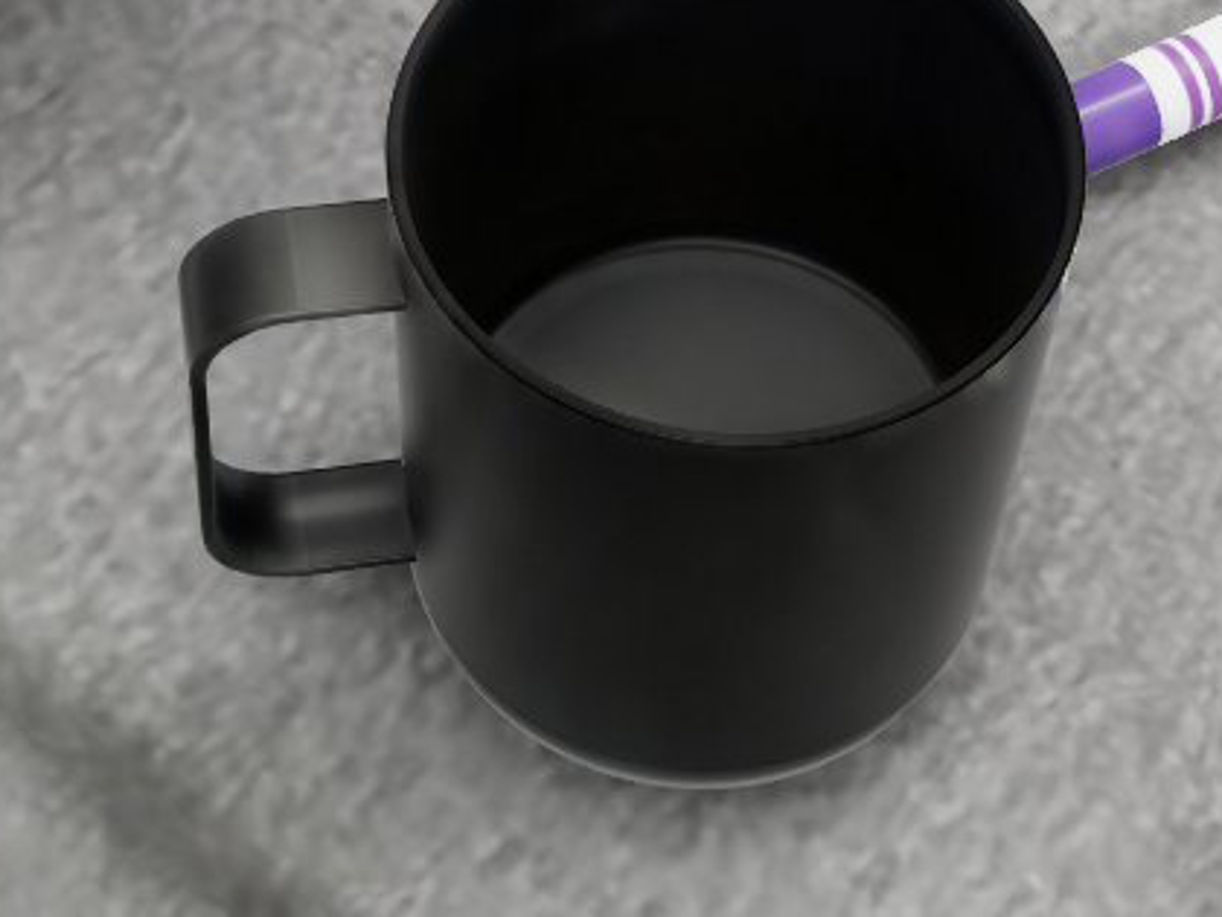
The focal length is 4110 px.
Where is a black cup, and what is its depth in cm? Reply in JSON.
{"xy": [615, 176], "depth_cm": 54.9}
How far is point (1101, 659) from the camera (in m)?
0.57
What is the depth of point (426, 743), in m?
0.55
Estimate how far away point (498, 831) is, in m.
0.55
